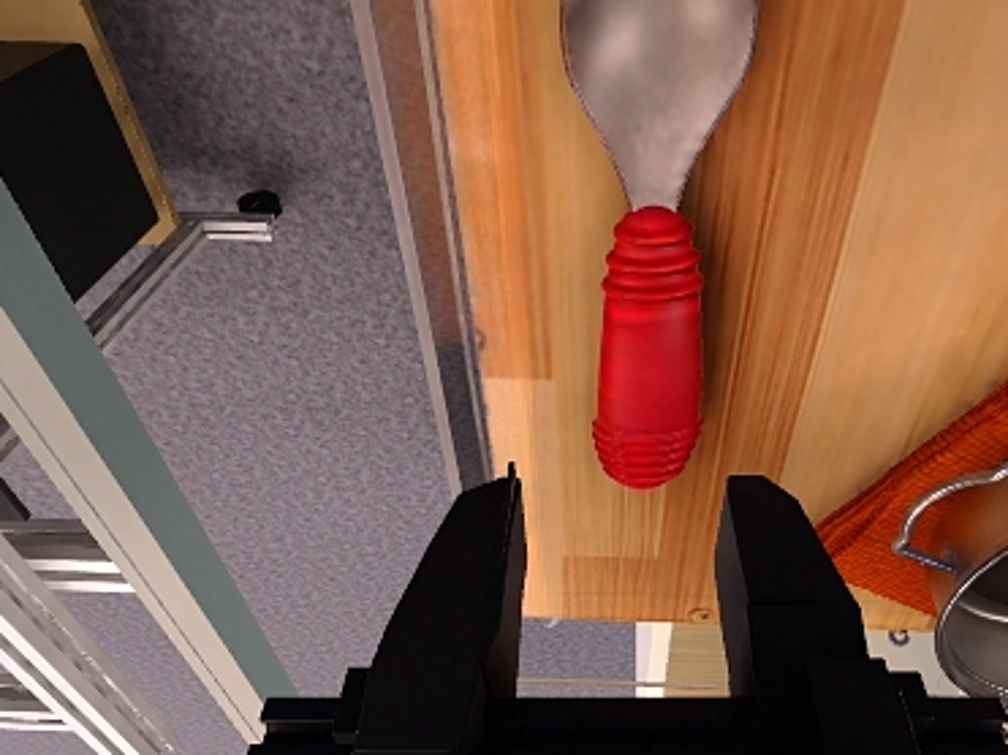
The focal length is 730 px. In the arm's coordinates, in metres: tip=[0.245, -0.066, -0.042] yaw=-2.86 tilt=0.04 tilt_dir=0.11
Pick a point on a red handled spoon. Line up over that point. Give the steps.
Red handled spoon: at (653, 47)
Where the gripper would land: (630, 387)
Gap right in the picture ≈ 0.003 m
Gap up in the picture ≈ 0.063 m
Picture right, in the arm's axes = (cos(yaw), sin(yaw)) = (cos(-2.86), sin(-2.86)) = (-0.961, -0.278)
Picture up, in the arm's axes = (-sin(yaw), cos(yaw)) = (0.278, -0.961)
Move = gap right × picture right + gap up × picture up = 0.003 × (-0.961, -0.278) + 0.063 × (0.278, -0.961) = (0.015, -0.061) m
New position = tip + move = (0.245, -0.066) + (0.015, -0.061) = (0.260, -0.127) m
Length of the move = √(0.015² + (-0.061)²) = 0.063 m
Already lined up (within 0.02 m)? 0.063 ≥ 0.02, so no
